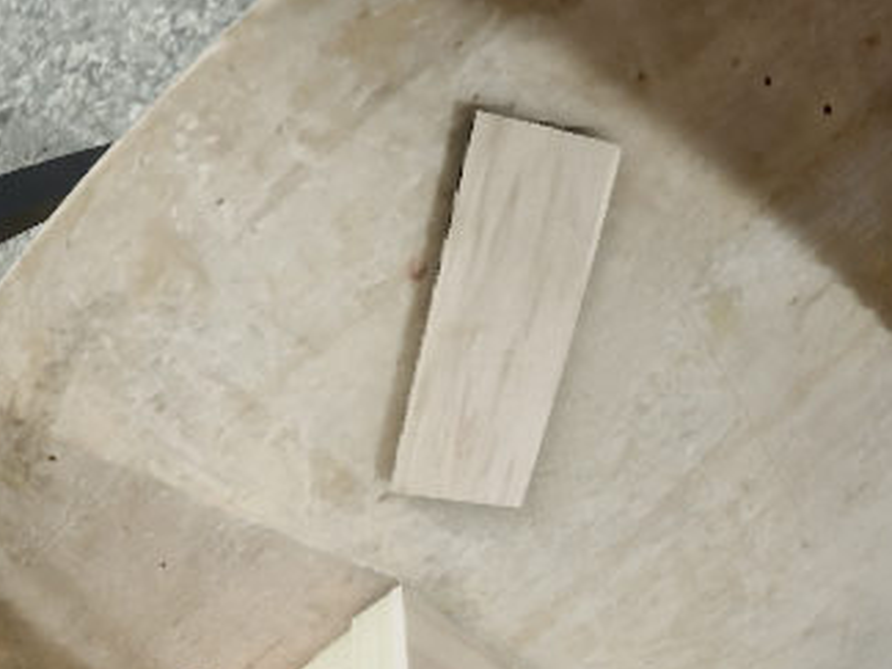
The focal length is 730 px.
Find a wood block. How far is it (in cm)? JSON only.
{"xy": [518, 177], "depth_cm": 25.8}
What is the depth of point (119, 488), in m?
0.303
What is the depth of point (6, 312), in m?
0.266
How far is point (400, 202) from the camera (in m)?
0.265
